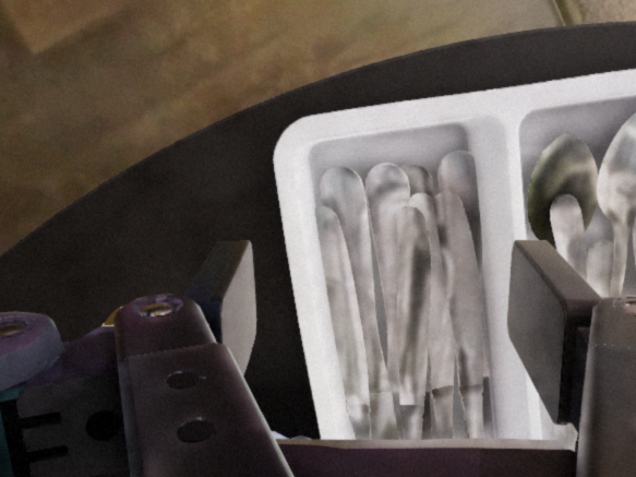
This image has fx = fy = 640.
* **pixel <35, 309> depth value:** 0.33 meters.
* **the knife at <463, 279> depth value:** 0.31 meters.
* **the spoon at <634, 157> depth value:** 0.30 meters.
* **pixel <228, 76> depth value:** 1.01 meters.
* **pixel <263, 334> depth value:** 0.33 meters.
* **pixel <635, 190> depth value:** 0.31 meters.
